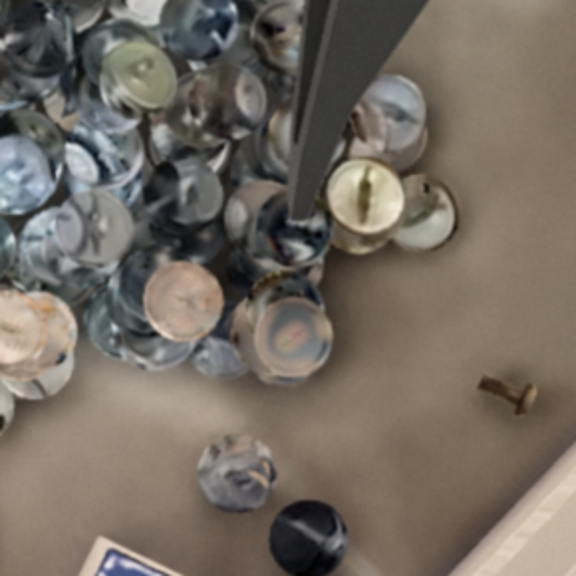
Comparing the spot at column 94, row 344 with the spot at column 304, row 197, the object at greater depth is the spot at column 94, row 344.
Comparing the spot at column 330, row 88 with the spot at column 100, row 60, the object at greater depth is the spot at column 100, row 60.
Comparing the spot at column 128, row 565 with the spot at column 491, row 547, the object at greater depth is the spot at column 491, row 547.
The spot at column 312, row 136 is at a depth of 66.9 centimetres.
